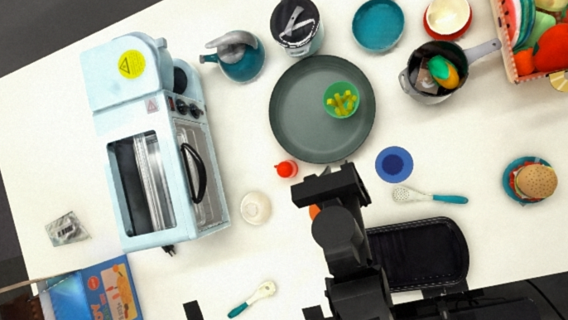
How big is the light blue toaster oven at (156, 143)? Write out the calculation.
Real size ≈ 44.5 cm
Edge pixels: (131, 32), (178, 242)
Size in pixels = √((178 − 131)² + (242 − 32)²) = 215 px
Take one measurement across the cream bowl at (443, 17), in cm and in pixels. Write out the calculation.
Real size ≈ 8.3 cm
Edge pixels: (434, 0), (462, 27)
Size in pixels = √((462 − 434)² + (27 − 0)²) = 39 px
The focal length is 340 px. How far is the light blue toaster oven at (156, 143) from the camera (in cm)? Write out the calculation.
Distance = focal length × real size / size in pixels = 340 × 44.5 / 215 = 70.4 cm
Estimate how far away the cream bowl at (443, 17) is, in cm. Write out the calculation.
Distance = focal length × real size / size in pixels = 340 × 8.3 / 39 = 72.4 cm
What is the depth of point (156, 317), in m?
0.967
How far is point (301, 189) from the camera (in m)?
0.468
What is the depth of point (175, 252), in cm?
94.3
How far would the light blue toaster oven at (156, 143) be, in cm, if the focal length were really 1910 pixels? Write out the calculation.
Distance = focal length × real size / size in pixels = 1910 × 44.5 / 215 = 395.3 cm
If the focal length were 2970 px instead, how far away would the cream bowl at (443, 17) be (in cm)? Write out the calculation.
Distance = focal length × real size / size in pixels = 2970 × 8.3 / 39 = 632.1 cm
